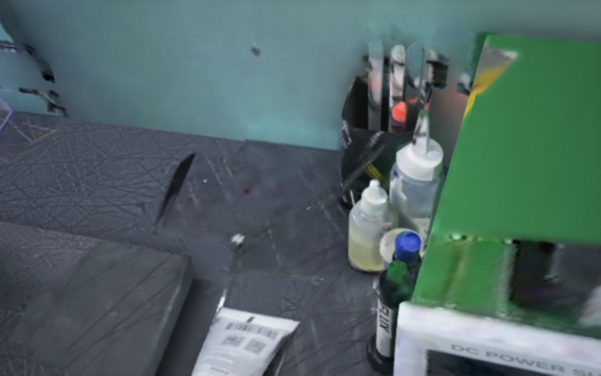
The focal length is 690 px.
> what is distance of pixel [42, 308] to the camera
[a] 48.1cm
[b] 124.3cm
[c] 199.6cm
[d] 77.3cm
[a] 48.1cm
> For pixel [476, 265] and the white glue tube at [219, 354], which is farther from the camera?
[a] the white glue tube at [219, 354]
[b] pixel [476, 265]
[a] the white glue tube at [219, 354]
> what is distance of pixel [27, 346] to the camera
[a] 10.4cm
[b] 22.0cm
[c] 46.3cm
[c] 46.3cm
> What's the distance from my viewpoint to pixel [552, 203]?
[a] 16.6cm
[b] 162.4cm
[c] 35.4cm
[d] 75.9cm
[c] 35.4cm
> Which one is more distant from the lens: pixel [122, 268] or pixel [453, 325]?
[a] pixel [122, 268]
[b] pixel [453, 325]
[a] pixel [122, 268]
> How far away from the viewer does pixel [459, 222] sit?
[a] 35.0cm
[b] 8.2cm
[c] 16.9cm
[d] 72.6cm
[a] 35.0cm
